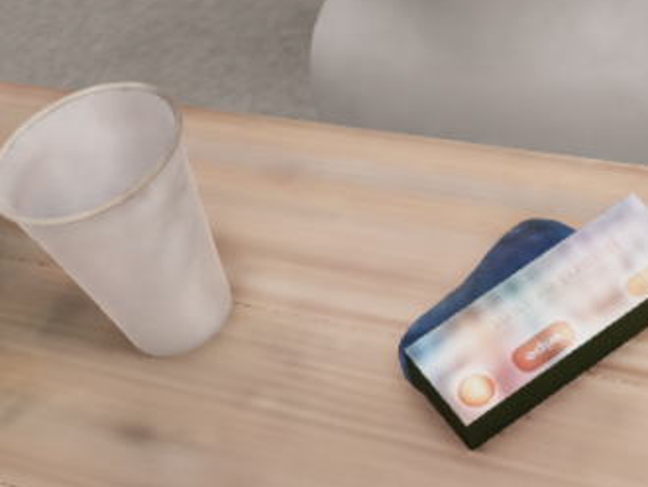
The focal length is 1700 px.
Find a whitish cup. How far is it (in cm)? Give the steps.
Position in the image: (85, 150)
Edges: (40, 110), (231, 296)
Apparent span = √((231 - 40)² + (296 - 110)²) = 267 px
Actual span ≈ 14.3 cm
Depth = focal length · actual span / apparent span = 1700 · 14.3 / 267 = 91.0 cm
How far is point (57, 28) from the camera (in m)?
2.060
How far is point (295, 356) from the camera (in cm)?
91.5
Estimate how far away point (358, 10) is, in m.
1.428
